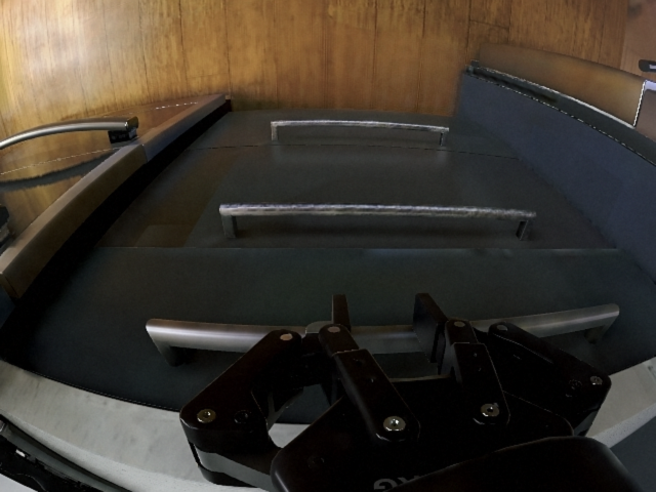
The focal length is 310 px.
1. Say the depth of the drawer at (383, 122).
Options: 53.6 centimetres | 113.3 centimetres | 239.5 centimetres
53.6 centimetres
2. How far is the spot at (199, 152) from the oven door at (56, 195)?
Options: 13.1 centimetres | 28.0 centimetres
28.0 centimetres
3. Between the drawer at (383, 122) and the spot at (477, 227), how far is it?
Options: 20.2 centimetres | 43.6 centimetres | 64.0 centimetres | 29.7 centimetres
29.7 centimetres
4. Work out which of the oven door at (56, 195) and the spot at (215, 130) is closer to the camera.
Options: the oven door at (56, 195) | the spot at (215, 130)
the oven door at (56, 195)
